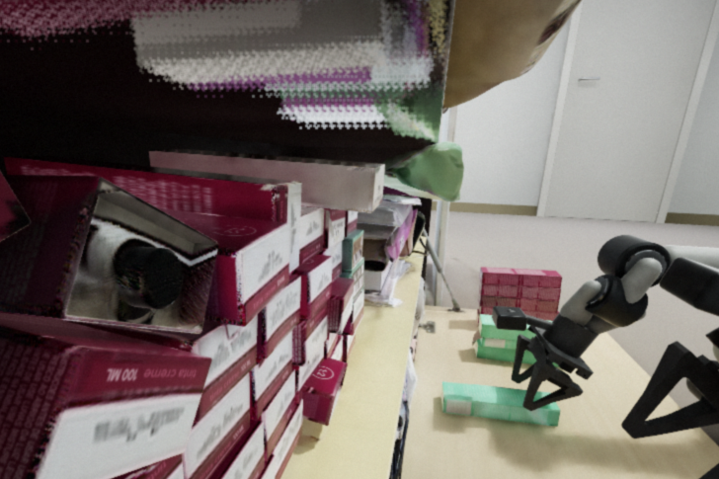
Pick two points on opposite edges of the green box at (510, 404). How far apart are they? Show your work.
Real size ≈ 18.0 cm
Endpoints: (440, 396), (560, 410)
Size in pixels = √((560 − 440)² + (410 − 396)²) = 121 px
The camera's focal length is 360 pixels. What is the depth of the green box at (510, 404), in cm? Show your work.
Distance from the camera = focal length × real size / size in pixels = 360 × 18.0 / 121 = 53.6 cm
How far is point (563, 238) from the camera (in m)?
2.164
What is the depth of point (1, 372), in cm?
7.2
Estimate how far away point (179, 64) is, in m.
0.133
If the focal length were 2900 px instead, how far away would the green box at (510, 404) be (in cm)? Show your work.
Distance from the camera = focal length × real size / size in pixels = 2900 × 18.0 / 121 = 431.4 cm
